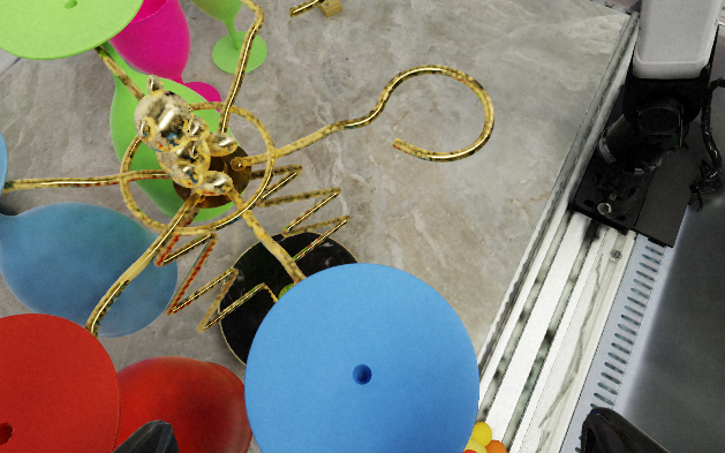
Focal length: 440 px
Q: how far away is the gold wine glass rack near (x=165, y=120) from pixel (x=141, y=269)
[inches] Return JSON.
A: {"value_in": 2.2}
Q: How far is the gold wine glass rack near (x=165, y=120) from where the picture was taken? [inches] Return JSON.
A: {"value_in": 5.9}
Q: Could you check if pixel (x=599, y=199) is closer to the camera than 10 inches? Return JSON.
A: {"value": false}
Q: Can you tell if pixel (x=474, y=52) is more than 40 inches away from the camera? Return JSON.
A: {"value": false}
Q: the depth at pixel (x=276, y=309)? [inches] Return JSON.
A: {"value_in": 5.8}
